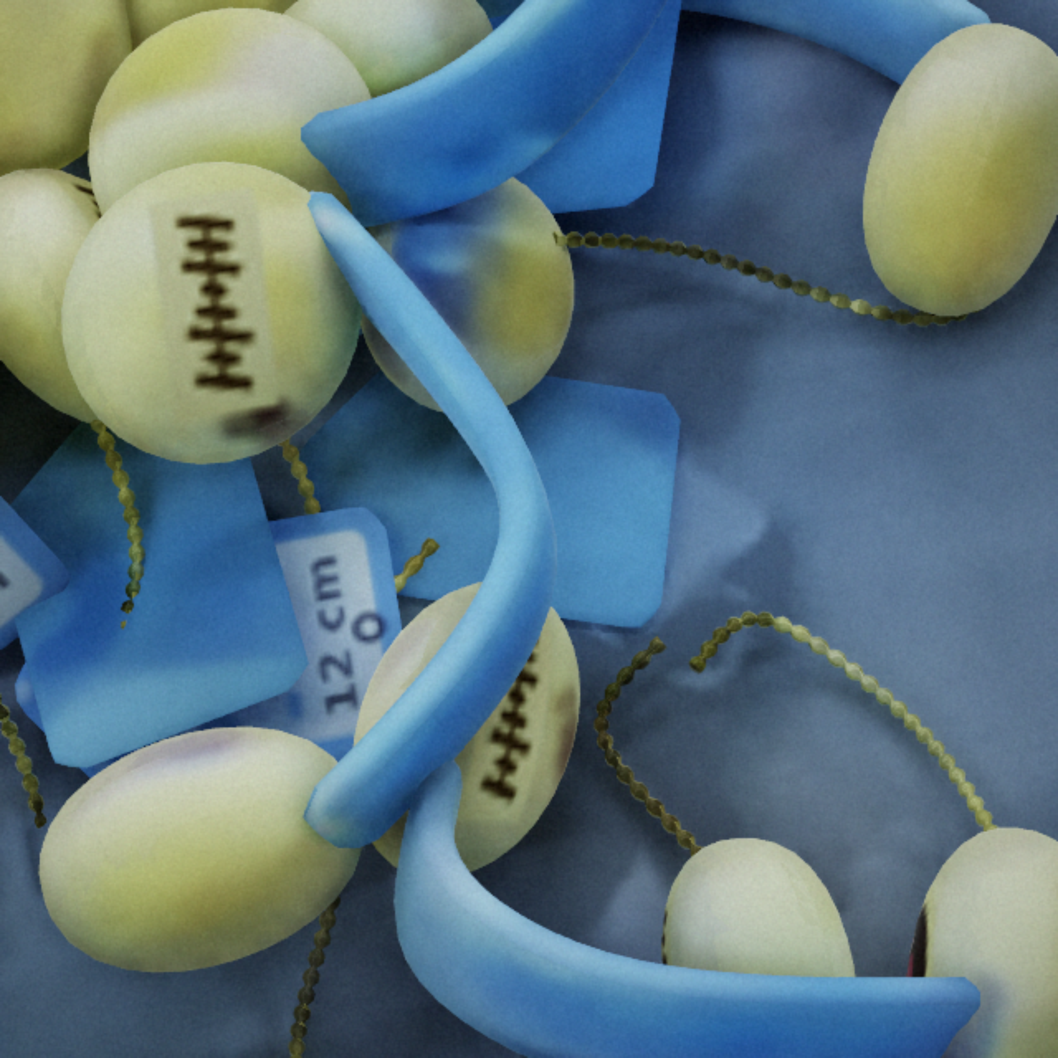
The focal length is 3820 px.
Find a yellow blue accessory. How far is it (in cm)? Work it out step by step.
Pixel: (159, 500)
Edges: (245, 163), (318, 915)
Size in the image = sqrt((318 - 245)^2 + (915 - 163)^2) = 756 px
Actual size: about 11.3 cm
Depth = focal length * actual size / size in the image = 3820 * 11.3 / 756 = 57.1 cm
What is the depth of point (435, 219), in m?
0.600
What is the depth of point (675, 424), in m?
0.612
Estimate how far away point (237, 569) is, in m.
0.594
